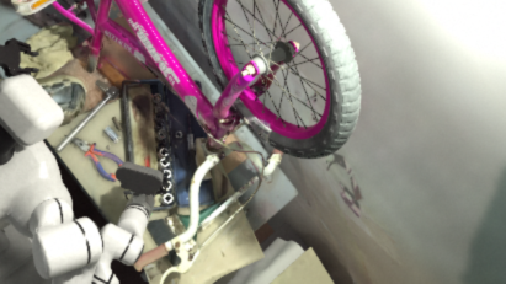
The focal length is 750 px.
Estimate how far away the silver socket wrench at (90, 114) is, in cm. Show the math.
Physical span ≈ 22.3 cm
Edges: (55, 150), (117, 88)
Span in pixels = sqrt((117 - 55)^2 + (150 - 88)^2) = 88 px
Distance = focal length * physical span / span in pixels = 750 * 22.3 / 88 = 190.1 cm
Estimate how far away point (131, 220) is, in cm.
151.7
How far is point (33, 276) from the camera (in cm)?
227.5
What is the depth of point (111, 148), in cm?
191.7
